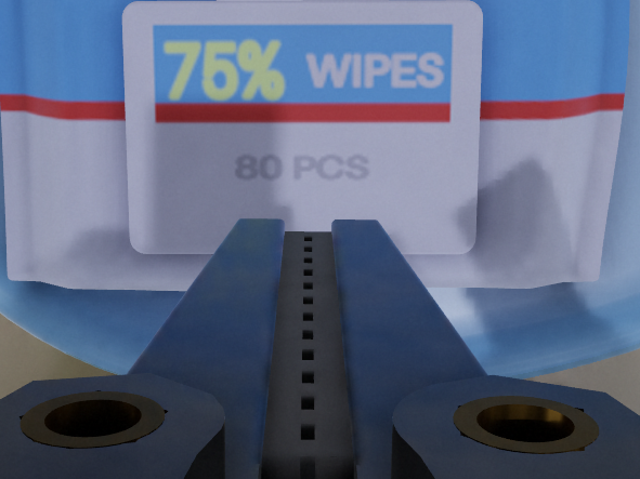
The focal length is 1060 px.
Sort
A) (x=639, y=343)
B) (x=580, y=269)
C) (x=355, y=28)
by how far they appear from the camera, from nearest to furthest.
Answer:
(x=355, y=28) < (x=580, y=269) < (x=639, y=343)

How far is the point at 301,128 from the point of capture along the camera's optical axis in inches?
9.82

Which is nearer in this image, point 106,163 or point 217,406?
point 217,406

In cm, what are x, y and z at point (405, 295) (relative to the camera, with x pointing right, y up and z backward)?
(0.6, -0.4, -7.9)

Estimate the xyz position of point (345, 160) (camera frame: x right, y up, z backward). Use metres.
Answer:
(0.006, 0.019, -0.251)

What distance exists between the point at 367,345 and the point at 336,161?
0.18 m

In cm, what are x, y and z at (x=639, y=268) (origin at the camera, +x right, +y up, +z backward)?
(9.2, -0.8, -30.5)

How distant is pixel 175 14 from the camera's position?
9.61 inches

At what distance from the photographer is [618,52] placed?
0.921 feet

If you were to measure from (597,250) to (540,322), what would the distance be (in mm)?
29

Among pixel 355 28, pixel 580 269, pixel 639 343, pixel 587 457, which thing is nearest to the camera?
pixel 587 457

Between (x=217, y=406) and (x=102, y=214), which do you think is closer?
(x=217, y=406)

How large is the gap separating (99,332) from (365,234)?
0.22 m

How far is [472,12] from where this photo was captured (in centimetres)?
24.4

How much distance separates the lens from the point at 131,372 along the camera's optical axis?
0.06 m

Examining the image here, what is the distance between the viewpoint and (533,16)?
251 mm

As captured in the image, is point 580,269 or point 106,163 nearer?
point 106,163

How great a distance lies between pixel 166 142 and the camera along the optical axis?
0.25 metres

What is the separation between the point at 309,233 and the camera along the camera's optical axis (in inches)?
4.07

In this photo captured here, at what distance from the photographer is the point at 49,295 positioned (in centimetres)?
30.5

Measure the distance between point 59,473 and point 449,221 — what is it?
21.9cm
